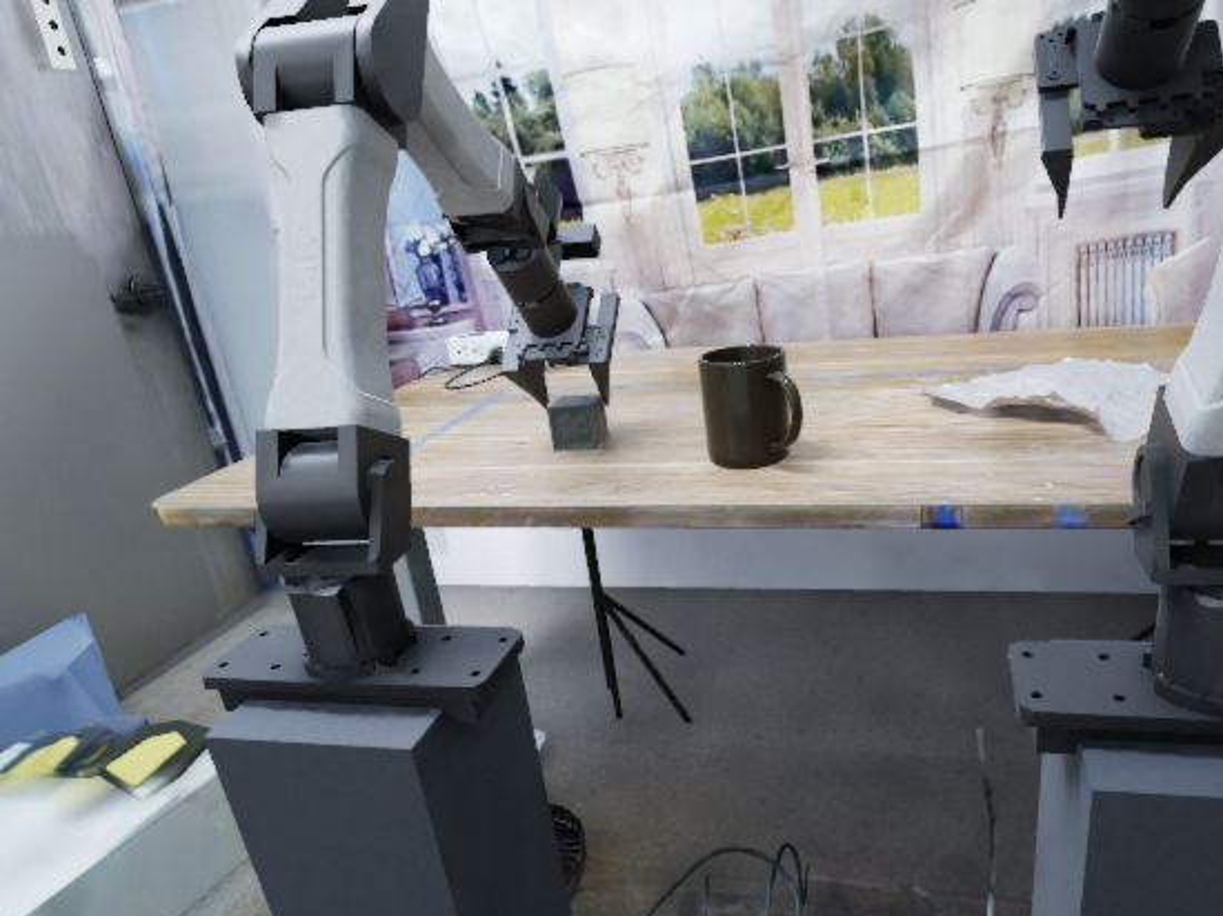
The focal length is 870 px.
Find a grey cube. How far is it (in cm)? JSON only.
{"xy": [570, 416], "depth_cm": 98.0}
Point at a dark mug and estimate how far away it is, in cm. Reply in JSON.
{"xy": [730, 390], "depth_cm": 84.3}
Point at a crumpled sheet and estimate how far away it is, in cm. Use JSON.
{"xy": [1041, 385], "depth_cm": 101.0}
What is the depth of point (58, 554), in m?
2.12
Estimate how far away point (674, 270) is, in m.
1.43
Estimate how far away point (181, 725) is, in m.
1.69
